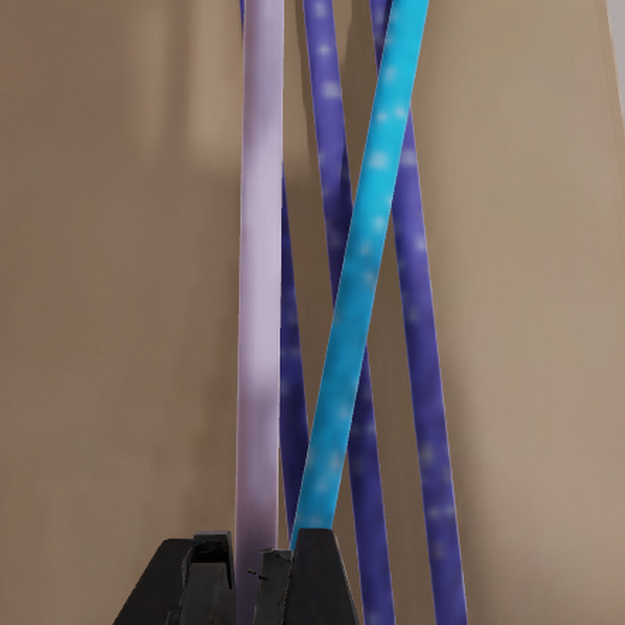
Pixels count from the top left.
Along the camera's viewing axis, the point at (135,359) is 16.6 centimeters out.
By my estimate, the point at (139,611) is 9.7 centimeters from the camera.
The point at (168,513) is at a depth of 16.4 centimeters.
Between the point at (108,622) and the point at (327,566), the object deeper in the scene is the point at (108,622).
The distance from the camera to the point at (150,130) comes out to 16.9 centimeters.
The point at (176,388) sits 16.5 centimeters from the camera.
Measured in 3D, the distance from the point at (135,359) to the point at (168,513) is 1.9 centimeters.
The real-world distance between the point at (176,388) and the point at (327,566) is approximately 6.7 centimeters.
